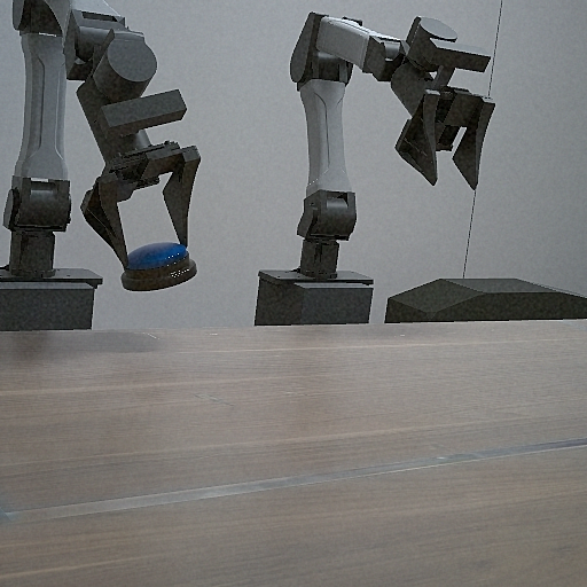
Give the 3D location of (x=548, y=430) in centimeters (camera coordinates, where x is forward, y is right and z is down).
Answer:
(105.9, 26.1, 14.0)

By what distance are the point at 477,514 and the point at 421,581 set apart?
14.2 cm

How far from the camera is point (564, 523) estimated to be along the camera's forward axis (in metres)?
0.82

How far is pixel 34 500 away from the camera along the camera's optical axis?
29.11 inches

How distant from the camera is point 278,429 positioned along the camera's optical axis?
95.8 cm

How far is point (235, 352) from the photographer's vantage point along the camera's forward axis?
1212 mm

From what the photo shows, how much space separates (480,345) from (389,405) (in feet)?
1.20

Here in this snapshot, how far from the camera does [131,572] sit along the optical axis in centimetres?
65.1

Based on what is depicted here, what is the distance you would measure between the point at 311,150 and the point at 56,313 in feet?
1.77

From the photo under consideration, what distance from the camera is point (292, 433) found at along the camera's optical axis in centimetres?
95.1

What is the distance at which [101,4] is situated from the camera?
4.130ft

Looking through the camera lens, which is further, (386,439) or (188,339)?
(188,339)

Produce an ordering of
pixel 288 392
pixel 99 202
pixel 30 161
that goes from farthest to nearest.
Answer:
pixel 30 161 → pixel 99 202 → pixel 288 392

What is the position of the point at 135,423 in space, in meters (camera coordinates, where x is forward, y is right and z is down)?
(0.926, -0.141, 0.116)

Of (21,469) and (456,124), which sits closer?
(21,469)

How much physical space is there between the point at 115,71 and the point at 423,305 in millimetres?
1569

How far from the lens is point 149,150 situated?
3.742 ft
